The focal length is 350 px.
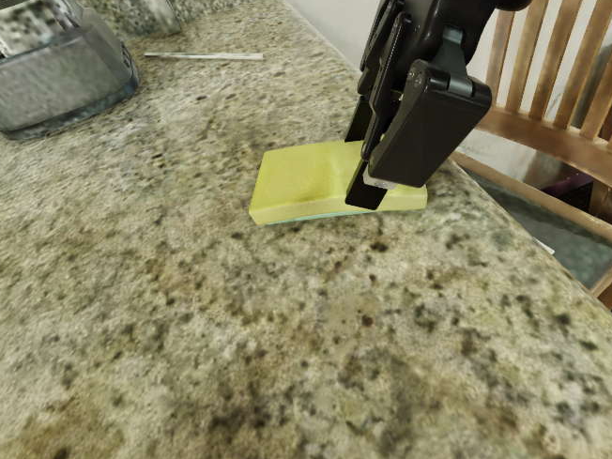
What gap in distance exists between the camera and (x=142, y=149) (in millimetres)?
347

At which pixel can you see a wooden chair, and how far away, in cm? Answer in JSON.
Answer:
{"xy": [610, 276], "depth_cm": 50.3}

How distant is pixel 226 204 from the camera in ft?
0.867

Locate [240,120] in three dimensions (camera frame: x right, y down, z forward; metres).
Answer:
(-0.059, -0.104, 0.340)

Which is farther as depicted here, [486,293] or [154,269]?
[154,269]

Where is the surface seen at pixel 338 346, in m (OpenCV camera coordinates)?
(0.017, 0.057, 0.172)

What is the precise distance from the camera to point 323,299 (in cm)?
19.1

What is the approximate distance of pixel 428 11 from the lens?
128 millimetres

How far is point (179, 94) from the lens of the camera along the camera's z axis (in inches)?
16.18

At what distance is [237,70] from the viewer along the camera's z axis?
1.371 feet

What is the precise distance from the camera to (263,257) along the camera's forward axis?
222 millimetres

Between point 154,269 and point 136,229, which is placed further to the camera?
point 136,229

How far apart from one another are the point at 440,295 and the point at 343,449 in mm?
83

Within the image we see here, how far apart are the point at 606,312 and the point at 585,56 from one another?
1.668 feet

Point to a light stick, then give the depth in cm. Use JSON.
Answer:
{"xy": [178, 54], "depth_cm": 48.1}

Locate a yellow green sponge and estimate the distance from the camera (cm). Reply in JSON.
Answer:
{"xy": [298, 179], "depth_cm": 23.5}

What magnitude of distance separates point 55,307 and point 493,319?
0.257m

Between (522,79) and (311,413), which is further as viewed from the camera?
(522,79)

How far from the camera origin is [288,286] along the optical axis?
20.3cm

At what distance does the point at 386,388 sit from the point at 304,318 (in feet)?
0.177
